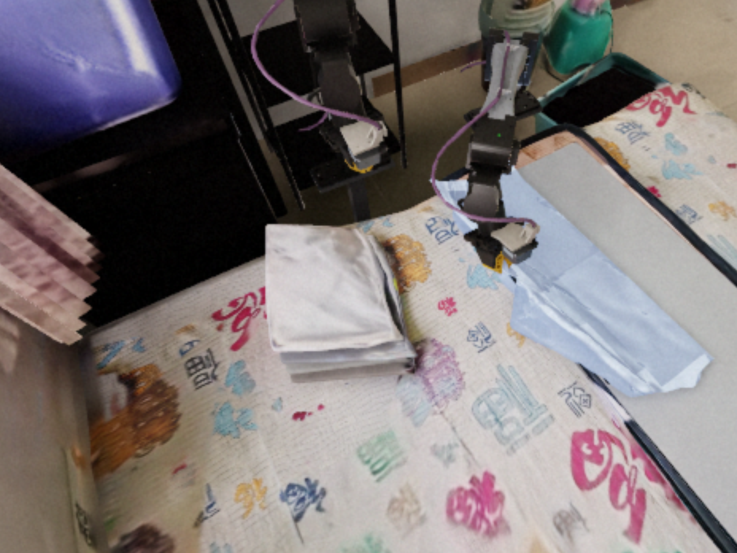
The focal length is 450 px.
- Which is more close to camera, the spot at pixel x=588, y=54 or the light blue garment at x=569, y=307?
= light blue garment at x=569, y=307
- Would you say the folded grey clothing at x=388, y=371 sits under 2000mm away from the camera?
= Yep.
- Measured from the camera, is the spot at pixel x=539, y=166 farther than the spot at pixel x=397, y=317?
= Yep.
- Let me check the distance from the folded grey clothing at x=388, y=371 to the spot at pixel x=539, y=166. [mm] Leave out the unit.
= 688
- How much distance lies between the light blue garment at x=569, y=307 and the spot at pixel x=18, y=148, point to point (mm)? Leave out the unit.
= 1027
- What's the depth to the spot at pixel x=18, y=148 (mm)? Leave out the unit.
= 839
